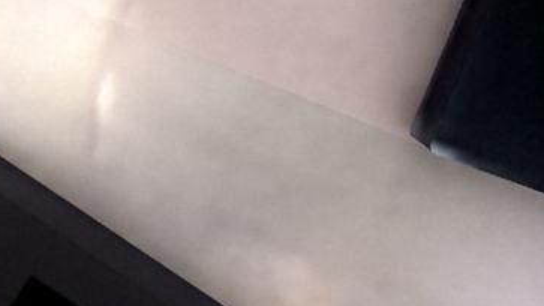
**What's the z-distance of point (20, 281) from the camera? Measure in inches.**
9.2 inches.

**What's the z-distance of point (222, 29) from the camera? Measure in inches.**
10.1 inches.

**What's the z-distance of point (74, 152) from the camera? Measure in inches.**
10.2 inches.

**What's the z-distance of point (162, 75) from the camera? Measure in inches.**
10.2 inches.

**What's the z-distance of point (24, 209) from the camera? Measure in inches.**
9.1 inches.

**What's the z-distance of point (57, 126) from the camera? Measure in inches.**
10.2 inches.

